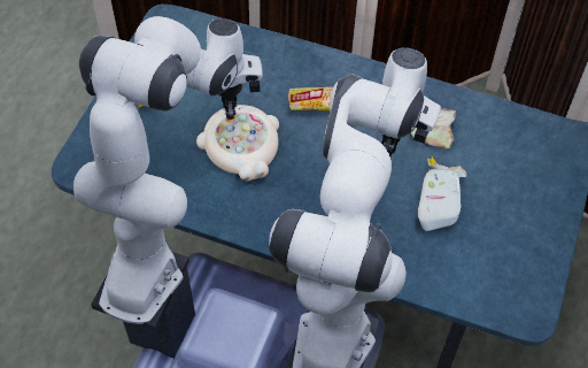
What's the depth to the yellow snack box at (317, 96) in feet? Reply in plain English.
Somewhere near 9 feet.
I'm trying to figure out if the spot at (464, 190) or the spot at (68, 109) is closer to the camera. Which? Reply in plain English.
the spot at (464, 190)
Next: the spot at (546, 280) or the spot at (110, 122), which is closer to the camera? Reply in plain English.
Closer: the spot at (110, 122)
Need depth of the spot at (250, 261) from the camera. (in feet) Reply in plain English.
The depth is 10 feet.
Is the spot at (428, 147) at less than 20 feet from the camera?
yes
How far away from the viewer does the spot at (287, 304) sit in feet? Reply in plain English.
It's 9 feet away.
